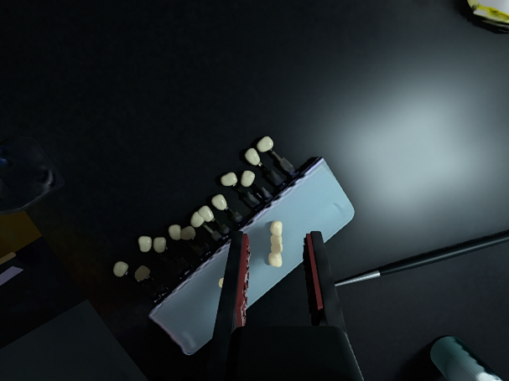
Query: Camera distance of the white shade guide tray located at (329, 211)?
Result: 16.5cm
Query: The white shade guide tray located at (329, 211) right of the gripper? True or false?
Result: true
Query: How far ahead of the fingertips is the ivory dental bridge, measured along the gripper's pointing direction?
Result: 1.3cm
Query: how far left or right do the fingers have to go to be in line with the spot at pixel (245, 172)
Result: left 1.8cm
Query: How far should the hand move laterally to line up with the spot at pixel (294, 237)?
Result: right 1.3cm
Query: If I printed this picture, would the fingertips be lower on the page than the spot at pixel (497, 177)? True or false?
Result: true
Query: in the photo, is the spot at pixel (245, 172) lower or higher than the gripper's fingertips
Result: higher
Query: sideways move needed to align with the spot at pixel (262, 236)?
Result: left 0.8cm
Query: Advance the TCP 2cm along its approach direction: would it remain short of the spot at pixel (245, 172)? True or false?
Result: true
